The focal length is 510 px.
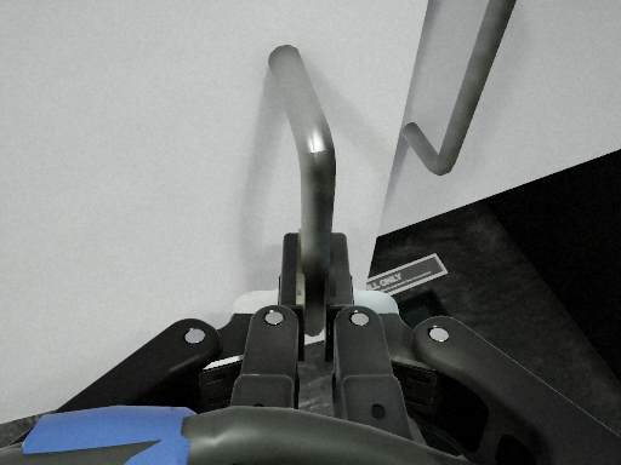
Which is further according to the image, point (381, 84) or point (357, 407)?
point (381, 84)

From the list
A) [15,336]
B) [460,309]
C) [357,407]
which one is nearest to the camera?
[357,407]

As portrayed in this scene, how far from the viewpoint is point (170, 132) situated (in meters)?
0.13

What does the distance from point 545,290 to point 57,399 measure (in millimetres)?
754

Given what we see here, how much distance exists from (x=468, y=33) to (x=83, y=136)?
156 mm

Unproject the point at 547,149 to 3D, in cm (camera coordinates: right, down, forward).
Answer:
(14.6, -5.1, 31.7)

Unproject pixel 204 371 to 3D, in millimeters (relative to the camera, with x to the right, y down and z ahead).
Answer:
(-25, 33, 121)

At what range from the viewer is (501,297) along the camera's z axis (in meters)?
0.81

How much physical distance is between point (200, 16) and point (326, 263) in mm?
68

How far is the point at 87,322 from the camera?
0.646 feet

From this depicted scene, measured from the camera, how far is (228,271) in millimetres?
194

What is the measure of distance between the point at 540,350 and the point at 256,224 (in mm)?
712

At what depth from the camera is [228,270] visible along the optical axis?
19.3 cm

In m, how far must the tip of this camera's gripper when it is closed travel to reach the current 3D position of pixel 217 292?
0.05

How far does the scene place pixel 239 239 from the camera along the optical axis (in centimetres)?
17.8

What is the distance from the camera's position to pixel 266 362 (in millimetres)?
115

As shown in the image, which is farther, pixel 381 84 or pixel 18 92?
pixel 381 84

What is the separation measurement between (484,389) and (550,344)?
29.31 inches

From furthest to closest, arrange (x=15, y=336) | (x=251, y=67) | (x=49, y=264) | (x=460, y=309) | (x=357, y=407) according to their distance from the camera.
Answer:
(x=460, y=309), (x=15, y=336), (x=49, y=264), (x=251, y=67), (x=357, y=407)

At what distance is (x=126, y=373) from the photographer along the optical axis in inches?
4.40

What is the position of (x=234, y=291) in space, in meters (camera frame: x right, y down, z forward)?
(-0.031, 0.024, 0.208)

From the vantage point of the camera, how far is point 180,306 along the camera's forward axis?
0.21 metres

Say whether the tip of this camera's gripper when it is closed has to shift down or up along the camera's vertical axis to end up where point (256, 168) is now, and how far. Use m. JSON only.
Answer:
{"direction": "up", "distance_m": 0.027}

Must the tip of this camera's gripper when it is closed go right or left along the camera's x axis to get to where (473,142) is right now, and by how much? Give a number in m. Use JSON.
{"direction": "right", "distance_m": 0.086}

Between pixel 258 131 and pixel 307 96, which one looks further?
pixel 258 131

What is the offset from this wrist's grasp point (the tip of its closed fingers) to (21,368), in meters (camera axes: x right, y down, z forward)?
(-0.122, 0.048, 0.042)

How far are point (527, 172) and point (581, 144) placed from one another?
39 millimetres
